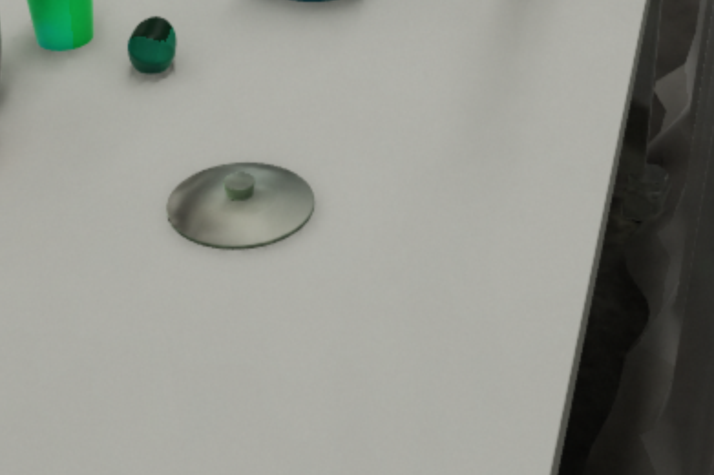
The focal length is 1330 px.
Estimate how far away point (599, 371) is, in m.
1.823
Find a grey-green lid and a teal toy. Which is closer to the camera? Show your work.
Grey-green lid: pixel (251, 190), depth: about 80.8 cm
Teal toy: pixel (157, 53), depth: about 96.0 cm
Comparison: 80.8 < 96.0
Closer to the camera: grey-green lid
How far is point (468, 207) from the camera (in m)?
0.808
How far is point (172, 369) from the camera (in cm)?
69.1
